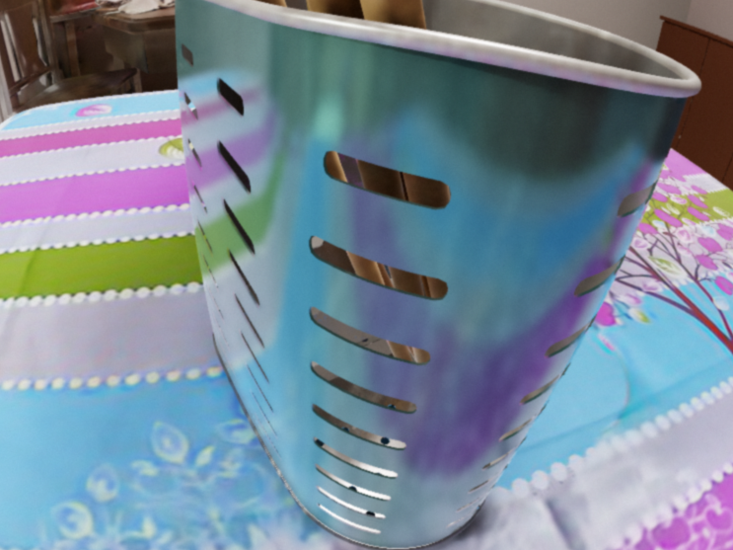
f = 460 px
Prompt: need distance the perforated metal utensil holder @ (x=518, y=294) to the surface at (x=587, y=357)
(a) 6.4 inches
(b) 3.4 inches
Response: (a) 6.4 inches

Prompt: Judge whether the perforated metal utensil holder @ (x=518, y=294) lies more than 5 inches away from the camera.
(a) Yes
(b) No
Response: (b) No

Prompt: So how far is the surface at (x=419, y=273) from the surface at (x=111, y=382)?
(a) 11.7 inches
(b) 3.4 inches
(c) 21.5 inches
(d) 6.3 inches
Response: (d) 6.3 inches

